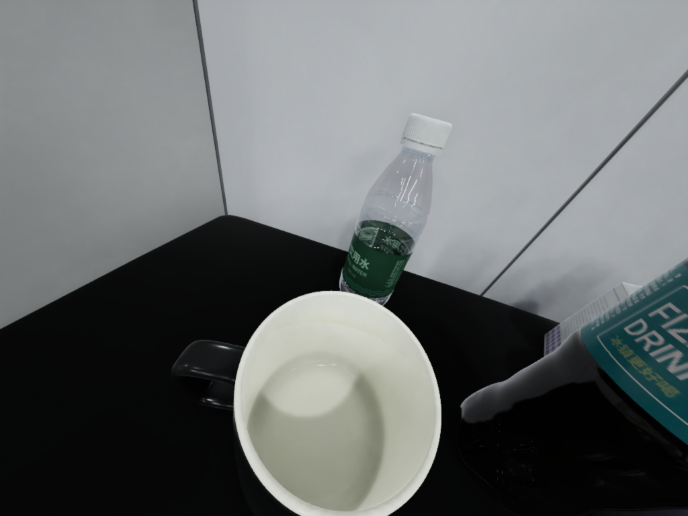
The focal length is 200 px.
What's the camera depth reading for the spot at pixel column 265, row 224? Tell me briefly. Approximately 31.9 cm.
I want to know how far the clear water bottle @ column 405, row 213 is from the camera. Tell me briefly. Roughly 15.3 cm.
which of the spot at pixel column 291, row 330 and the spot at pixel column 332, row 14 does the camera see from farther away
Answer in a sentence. I think the spot at pixel column 332, row 14.
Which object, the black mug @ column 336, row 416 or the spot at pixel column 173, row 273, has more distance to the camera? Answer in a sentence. The spot at pixel column 173, row 273 is deeper.
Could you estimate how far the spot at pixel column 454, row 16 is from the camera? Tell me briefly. Maybe 15.9 cm.
